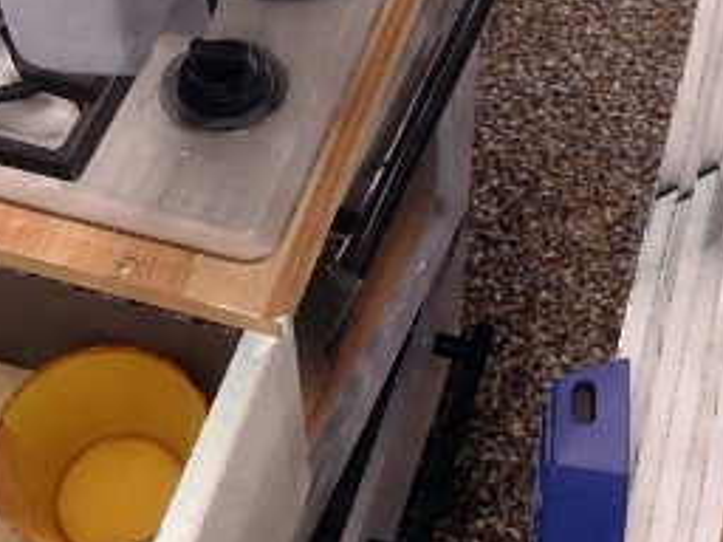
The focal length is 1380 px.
Along the viewing direction, how far away is the oven door @ (410, 416)? Use metres. No need to be exact. Number only.
0.90

Along the viewing direction, how far away is the stove knob @ (227, 83)? Use metres. No need to be exact. Number only.
0.50

Along the viewing direction, how far away is the point at (653, 52)? Use metres. No need to be exact. Number only.
1.27

